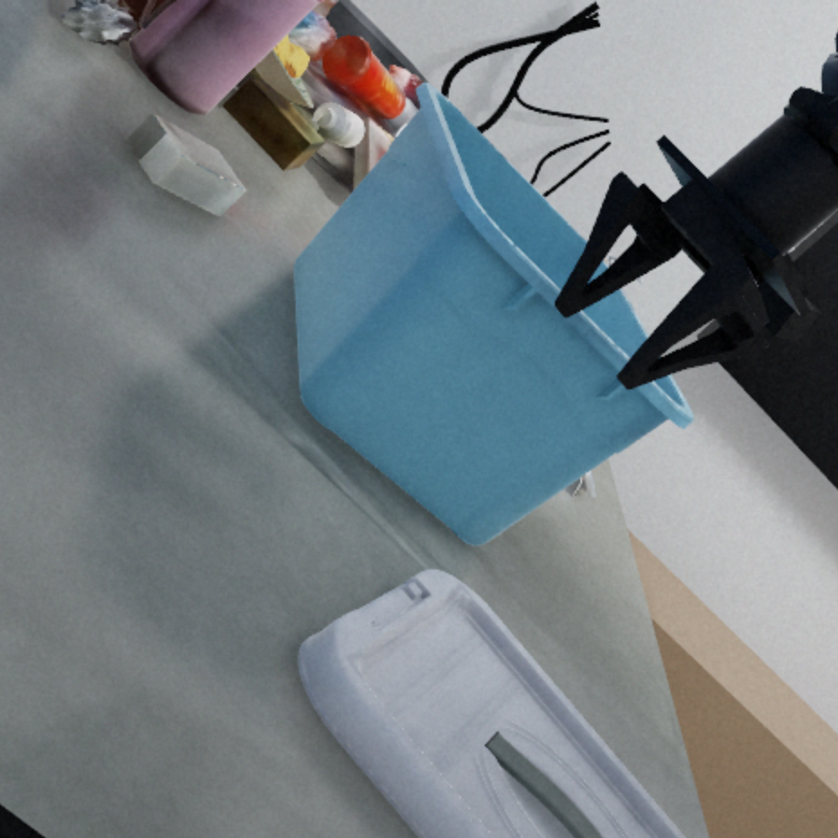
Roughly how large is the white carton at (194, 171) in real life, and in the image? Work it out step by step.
True span ≈ 8.4 cm
Endpoints: (130, 134), (239, 197)
Span in the image = √((239 − 130)² + (197 − 134)²) = 126 px
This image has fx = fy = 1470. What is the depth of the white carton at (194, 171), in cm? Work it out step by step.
Distance = focal length × true span ÷ span in the image = 1470 × 8.4 ÷ 126 = 98.0 cm
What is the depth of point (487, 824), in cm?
66.7
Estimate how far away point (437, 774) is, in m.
0.640
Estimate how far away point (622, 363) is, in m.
0.887
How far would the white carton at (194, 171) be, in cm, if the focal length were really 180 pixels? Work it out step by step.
Distance = focal length × true span ÷ span in the image = 180 × 8.4 ÷ 126 = 12.0 cm
